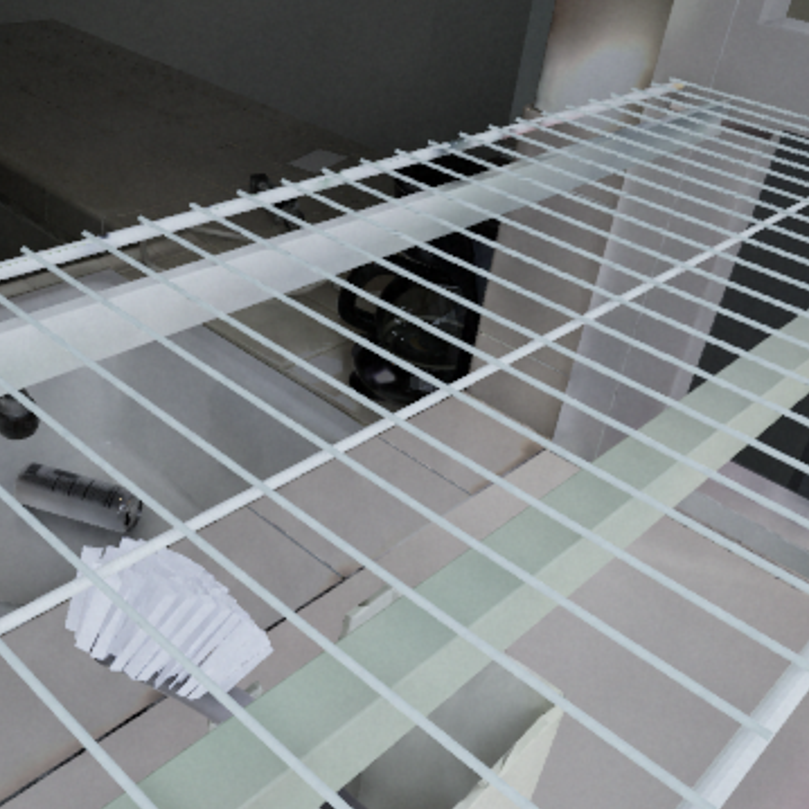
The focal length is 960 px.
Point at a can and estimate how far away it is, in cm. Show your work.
Position in the image: (102, 494)
Endpoints: (13, 478), (139, 514)
Size in pixels = sqrt((139 - 13)^2 + (514 - 478)^2) = 131 px
Real size ≈ 16.3 cm
Distance = focal length * real size / size in pixels = 960 * 16.3 / 131 = 119.5 cm
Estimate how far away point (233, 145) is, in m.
1.710
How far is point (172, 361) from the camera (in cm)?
118.7
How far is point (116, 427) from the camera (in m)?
1.337
